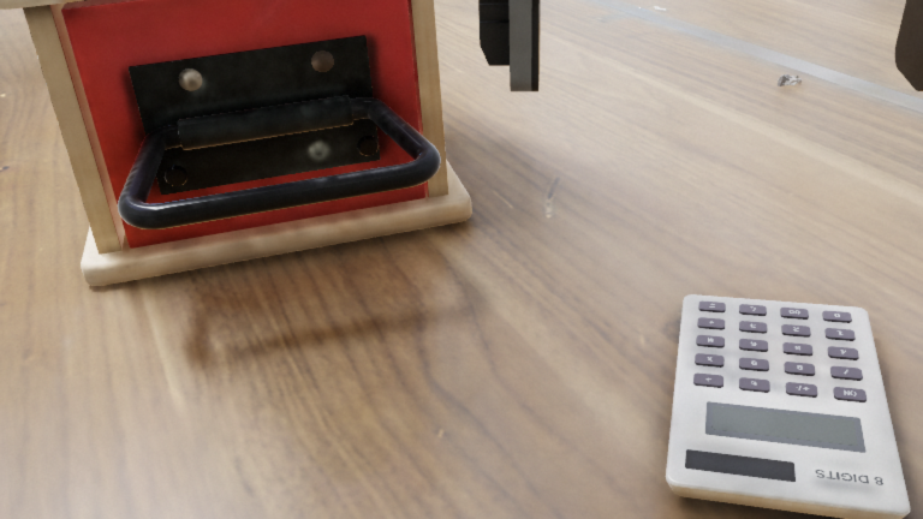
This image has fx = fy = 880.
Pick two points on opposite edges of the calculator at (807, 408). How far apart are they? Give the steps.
Real size ≈ 5.4 cm
Edge pixels: (673, 399), (890, 415)
Apparent size = √((890 - 673)² + (415 - 399)²) = 218 px
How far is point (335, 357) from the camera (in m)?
0.279
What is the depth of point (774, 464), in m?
0.215
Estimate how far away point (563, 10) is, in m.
0.624
